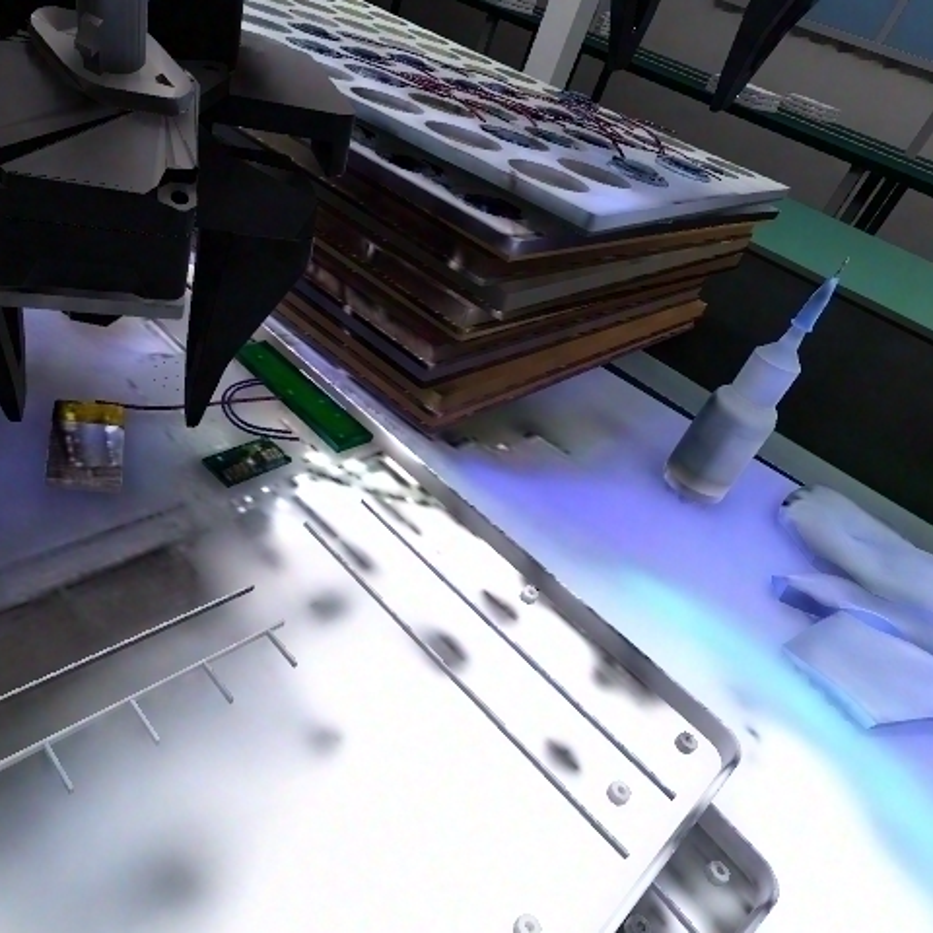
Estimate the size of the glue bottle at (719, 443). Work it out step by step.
Physical size: about 5.0 cm
Edge pixels: (684, 497), (749, 400)
Apparent size = sqrt((749 - 684)^2 + (497 - 400)^2) = 117 px
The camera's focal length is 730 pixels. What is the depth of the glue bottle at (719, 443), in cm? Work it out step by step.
Distance = focal length * physical size / apparent size = 730 * 5.0 / 117 = 31.2 cm
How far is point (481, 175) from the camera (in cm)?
26.8
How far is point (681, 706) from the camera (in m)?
0.205
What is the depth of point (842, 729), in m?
0.239
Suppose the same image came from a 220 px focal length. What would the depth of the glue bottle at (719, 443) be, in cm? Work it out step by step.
Distance = focal length * physical size / apparent size = 220 * 5.0 / 117 = 9.4 cm
